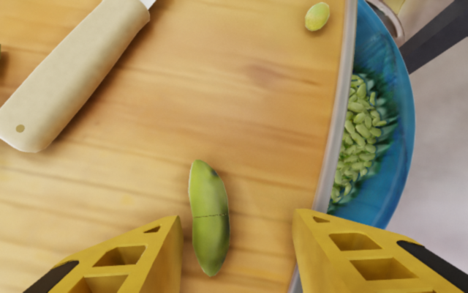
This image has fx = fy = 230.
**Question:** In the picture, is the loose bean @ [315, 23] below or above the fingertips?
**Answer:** In the picture, the loose bean @ [315, 23] is above the fingertips.

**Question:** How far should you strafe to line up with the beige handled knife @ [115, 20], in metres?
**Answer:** 0.051 m left or so.

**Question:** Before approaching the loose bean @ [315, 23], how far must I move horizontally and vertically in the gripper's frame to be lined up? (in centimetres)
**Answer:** To line the gripper up with the loose bean @ [315, 23] in its own frame, it should move 3.9 cm right and 6.8 cm up.

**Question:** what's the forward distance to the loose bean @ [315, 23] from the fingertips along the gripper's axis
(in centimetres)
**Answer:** Roughly 5.8 cm.

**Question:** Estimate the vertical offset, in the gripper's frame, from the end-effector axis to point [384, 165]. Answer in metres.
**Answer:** The gripper's vertical error to point [384, 165], expressed in its own frame, is 0.069 m down.

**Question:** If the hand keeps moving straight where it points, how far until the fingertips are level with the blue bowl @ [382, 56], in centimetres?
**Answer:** Something like 21.5 cm.

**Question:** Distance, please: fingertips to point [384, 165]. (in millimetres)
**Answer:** roughly 226 mm

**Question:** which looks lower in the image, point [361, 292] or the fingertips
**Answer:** In the image, point [361, 292] appears lower than the fingertips.

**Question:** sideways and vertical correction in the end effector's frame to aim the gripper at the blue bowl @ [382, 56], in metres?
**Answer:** The gripper should go 0.178 m right and 0.032 m up.

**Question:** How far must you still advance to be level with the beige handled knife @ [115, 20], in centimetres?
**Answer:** 4.9 cm or so.

